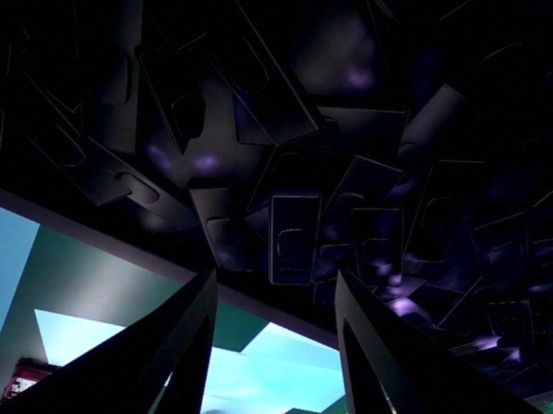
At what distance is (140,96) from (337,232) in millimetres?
77

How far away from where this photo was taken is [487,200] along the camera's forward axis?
117 mm

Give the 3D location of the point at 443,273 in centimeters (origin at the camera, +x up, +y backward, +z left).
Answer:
(-2.6, -14.1, -6.6)

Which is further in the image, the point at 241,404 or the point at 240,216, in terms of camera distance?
the point at 241,404

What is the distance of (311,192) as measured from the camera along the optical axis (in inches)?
4.12

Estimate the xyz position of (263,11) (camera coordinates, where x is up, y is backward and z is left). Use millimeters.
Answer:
(45, -82, 3)

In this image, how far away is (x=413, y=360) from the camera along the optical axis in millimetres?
62

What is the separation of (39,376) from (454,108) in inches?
13.43

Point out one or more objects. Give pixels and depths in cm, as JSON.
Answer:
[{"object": "black block", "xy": [305, 200], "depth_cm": 10.5}, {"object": "pale blue strip", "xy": [285, 385], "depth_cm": 29.9}]

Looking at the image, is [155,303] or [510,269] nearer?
[510,269]

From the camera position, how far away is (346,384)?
0.099m

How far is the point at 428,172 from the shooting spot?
4.20 inches

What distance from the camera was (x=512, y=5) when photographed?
0.232 feet

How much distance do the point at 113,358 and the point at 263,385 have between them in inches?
10.61

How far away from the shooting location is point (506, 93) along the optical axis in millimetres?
87

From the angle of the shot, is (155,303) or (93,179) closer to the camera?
(93,179)

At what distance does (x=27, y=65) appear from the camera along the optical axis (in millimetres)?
89

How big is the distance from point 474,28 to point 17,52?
10.7 centimetres
